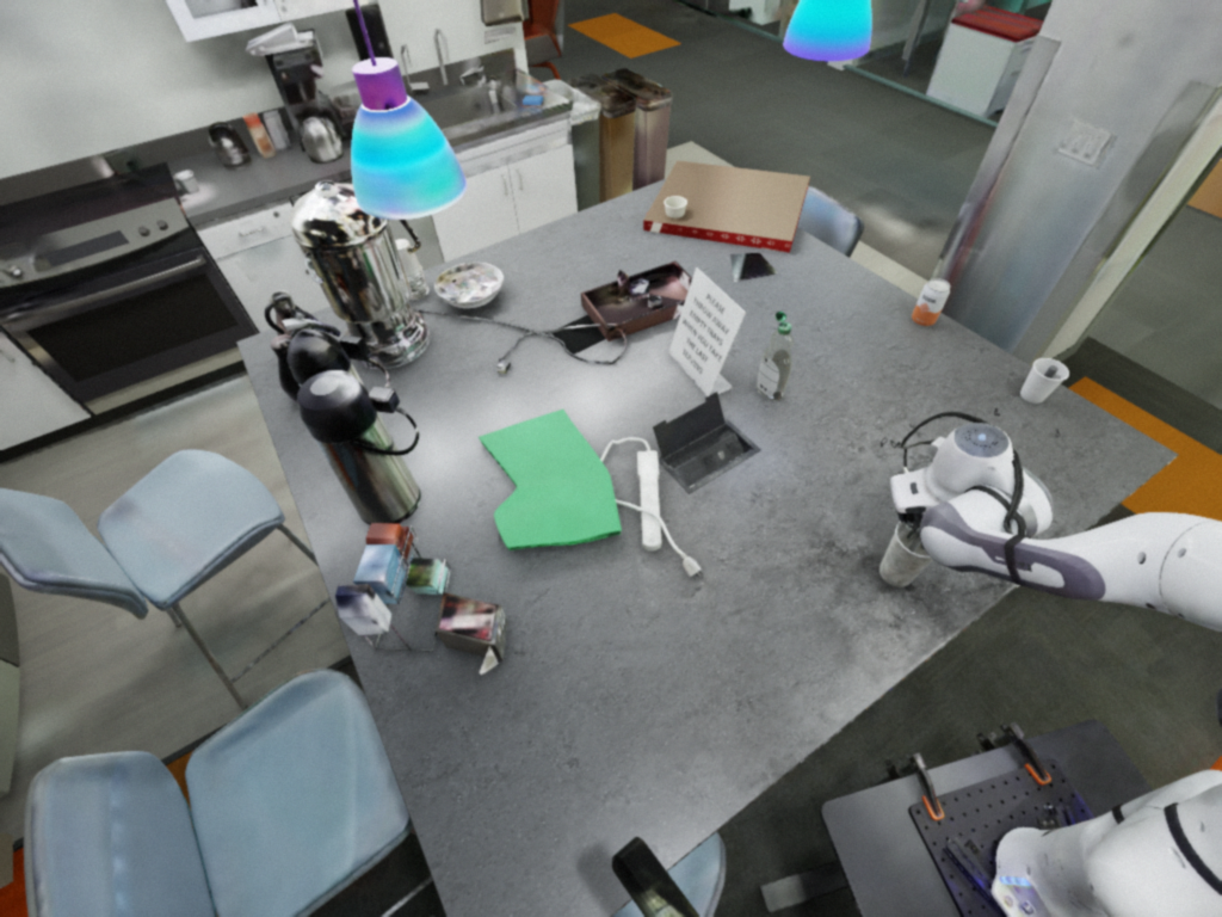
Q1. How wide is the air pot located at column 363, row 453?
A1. 0.19m.

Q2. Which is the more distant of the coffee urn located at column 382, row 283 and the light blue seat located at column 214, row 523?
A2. The light blue seat.

